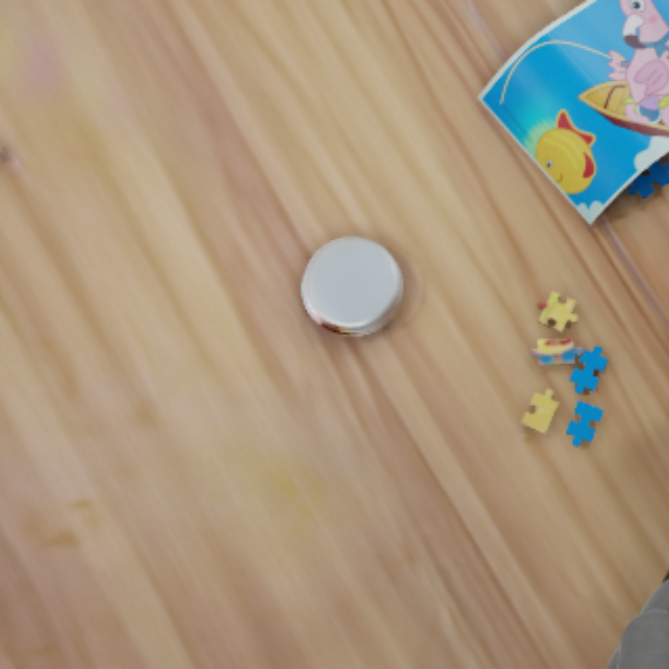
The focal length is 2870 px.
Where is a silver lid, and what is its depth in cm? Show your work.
Position in the image: (339, 295)
Endpoints: (316, 251), (387, 321)
Size in pixels = √((387 − 316)² + (321 − 251)²) = 100 px
Physical size ≈ 5.7 cm
Distance = focal length × physical size ÷ size in pixels = 2870 × 5.7 ÷ 100 = 163.6 cm
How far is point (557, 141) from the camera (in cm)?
164.1
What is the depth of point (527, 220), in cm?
164.3
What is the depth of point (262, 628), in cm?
158.4
